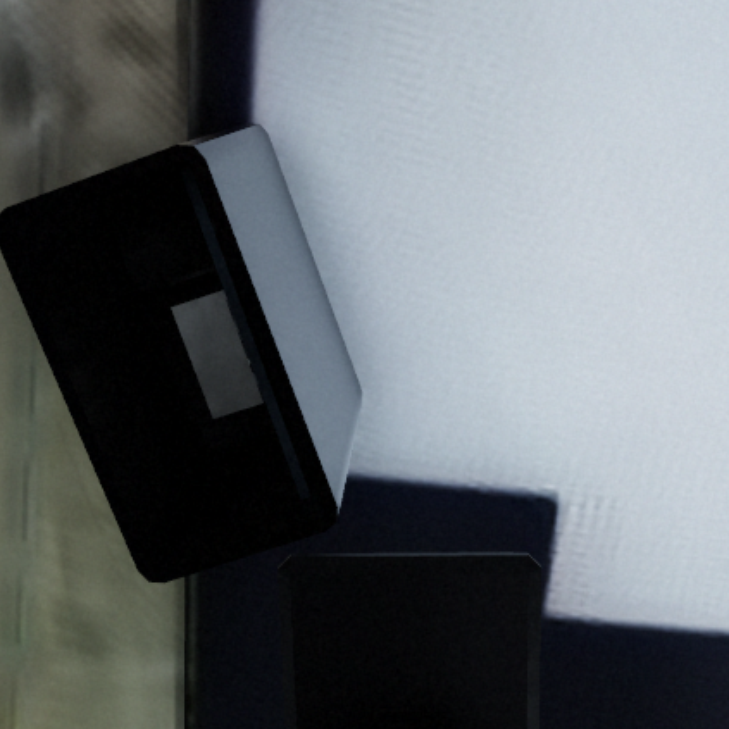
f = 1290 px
How much more depth does the spot at (312, 448) have than the spot at (495, 664)?
=> 2.2 centimeters
Report the depth value at the spot at (207, 348).
A: 7.4 centimeters
B: 2.1 centimeters
C: 14.0 centimeters
D: 3.9 centimeters
=> C
Tell me how far it is between the spot at (193, 309) and the spot at (207, 348).
=> 0.5 centimeters
Estimate the camera's range to the spot at (42, 326).
A: 4.6 centimeters
B: 7.8 centimeters
C: 13.3 centimeters
=> C
distance camera the spot at (455, 545)
A: 77.2 centimeters
B: 19.0 centimeters
C: 48.4 centimeters
D: 30.3 centimeters
=> B
Is it more than 11 centimeters from the camera to the spot at (574, 249)?
A: Yes
B: No
=> A
I'd like the distance from the camera to the spot at (193, 309).
A: 19.7 centimeters
B: 13.9 centimeters
=> B
